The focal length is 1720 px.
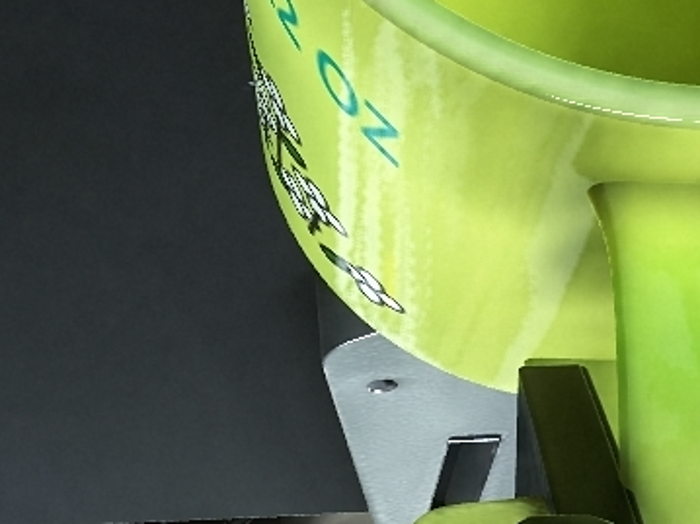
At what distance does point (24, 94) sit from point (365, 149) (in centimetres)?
15.3

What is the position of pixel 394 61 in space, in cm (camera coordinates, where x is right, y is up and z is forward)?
(0.4, 1.7, 14.2)

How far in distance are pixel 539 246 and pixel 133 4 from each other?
13.8cm

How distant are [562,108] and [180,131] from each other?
0.193 meters

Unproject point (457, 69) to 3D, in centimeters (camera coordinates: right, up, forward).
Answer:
(0.8, 1.5, 13.6)

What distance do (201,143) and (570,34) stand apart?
11.2 cm

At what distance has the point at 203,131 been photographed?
1.053ft

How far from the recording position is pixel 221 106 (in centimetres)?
31.4

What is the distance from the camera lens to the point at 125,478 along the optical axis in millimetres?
468

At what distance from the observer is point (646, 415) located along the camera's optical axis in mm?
141

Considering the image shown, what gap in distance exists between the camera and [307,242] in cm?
22.0

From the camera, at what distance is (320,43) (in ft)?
0.504

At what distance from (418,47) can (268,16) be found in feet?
0.112

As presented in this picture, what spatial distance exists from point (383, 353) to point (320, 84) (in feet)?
0.666

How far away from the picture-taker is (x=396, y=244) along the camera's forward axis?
18.5cm

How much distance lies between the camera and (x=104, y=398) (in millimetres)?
422

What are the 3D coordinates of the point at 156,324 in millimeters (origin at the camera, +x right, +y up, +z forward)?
(-44, -14, 389)

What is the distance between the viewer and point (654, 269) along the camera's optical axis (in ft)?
0.466
